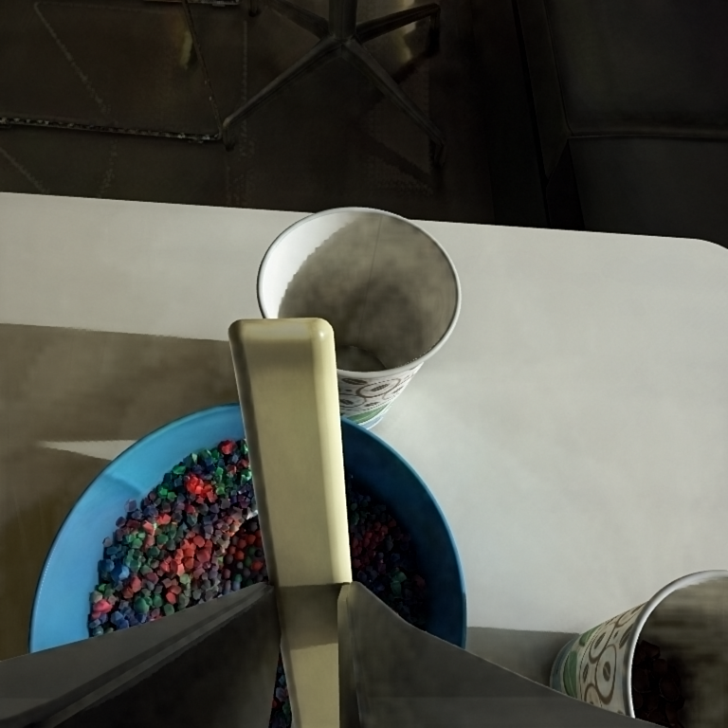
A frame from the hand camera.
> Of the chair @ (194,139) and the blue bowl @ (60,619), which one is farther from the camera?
The chair
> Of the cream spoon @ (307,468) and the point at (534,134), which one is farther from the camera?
The point at (534,134)
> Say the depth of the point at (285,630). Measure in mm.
93 millimetres
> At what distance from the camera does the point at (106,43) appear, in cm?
159.3 centimetres
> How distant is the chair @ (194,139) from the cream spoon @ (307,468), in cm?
153.6 centimetres
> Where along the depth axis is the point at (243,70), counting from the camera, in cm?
158.3 centimetres
